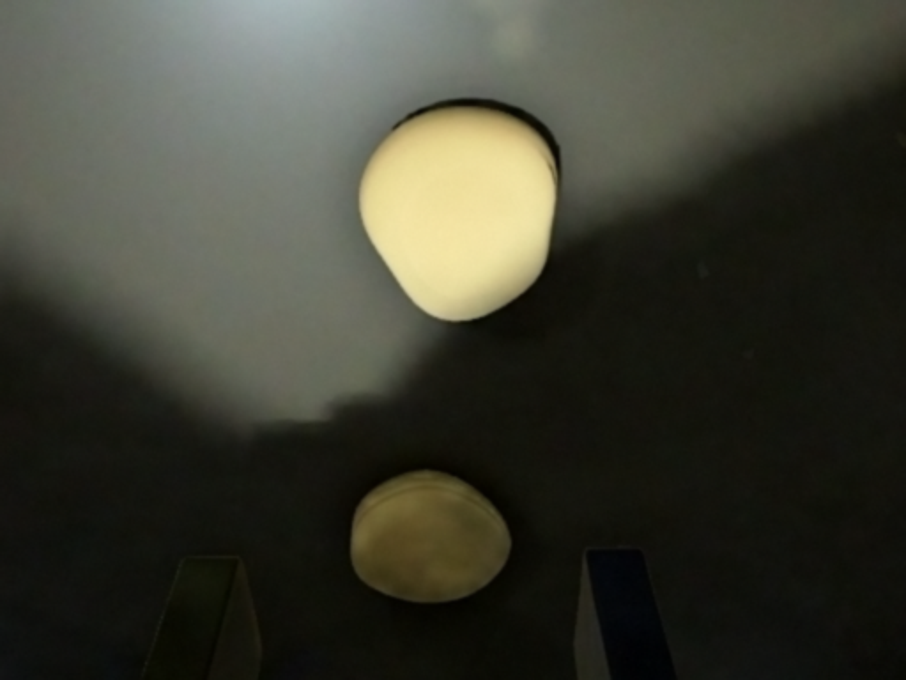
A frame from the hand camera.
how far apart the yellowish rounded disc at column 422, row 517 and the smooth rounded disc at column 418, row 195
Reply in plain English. About 2.0 inches, straight-line.
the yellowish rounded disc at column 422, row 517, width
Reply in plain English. roughly 0.9 inches
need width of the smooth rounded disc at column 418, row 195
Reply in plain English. My estimate is 0.9 inches.
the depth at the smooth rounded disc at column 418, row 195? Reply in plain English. About 3.3 inches.
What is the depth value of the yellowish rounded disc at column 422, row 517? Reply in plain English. Close to 4.5 inches.
